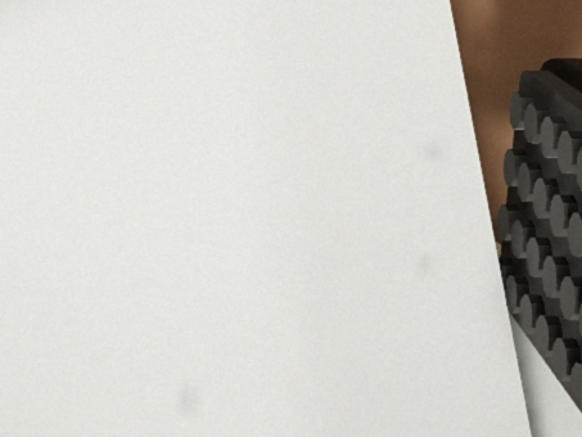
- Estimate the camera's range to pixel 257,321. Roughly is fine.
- Around 10 centimetres.
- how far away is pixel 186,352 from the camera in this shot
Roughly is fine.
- Around 10 centimetres.
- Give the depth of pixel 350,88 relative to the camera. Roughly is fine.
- Estimated at 10 centimetres.
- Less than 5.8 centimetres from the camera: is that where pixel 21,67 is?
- Nope.
